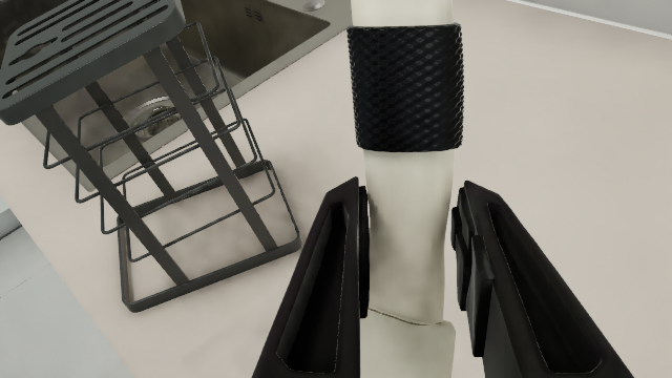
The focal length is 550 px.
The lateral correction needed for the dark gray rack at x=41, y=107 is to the left.
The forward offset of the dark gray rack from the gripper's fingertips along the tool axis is 17 cm.
